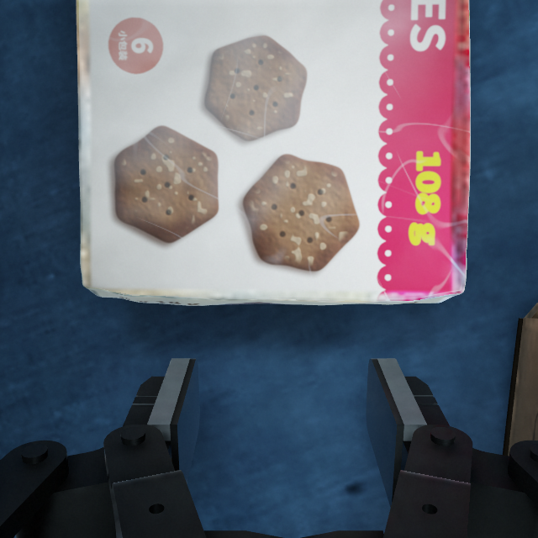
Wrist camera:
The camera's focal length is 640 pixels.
[request] Estimate how much forward motion is left before the fingertips draw level with the point at (146, 56). Use centimetres. Format: JSON
[reply] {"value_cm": 1.6}
[request] To center the gripper's aim on the point at (146, 56), which vertical direction in the camera picture? Format: JSON
[reply] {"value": "up"}
[request] What's the z-distance of the point at (219, 78) from the camera? Use centimetres. Format: JSON
[reply] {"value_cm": 16.4}
[request] Starting from the current fingertip position, how should the arm move in the gripper frame to reach the point at (301, 121)? Use centimetres. Format: JSON Positive means right and down and forward.
[reply] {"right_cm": 0.4, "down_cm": -7.2, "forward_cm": 1.3}
[request] The point at (219, 78), relative to the gripper: left side or right side? Format: JSON
[reply] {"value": "left"}
[request] In the left-right direction, how far is the point at (146, 56) from the fingers? Use centimetres. Format: JSON Count right as positive.
[reply] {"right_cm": -3.5}
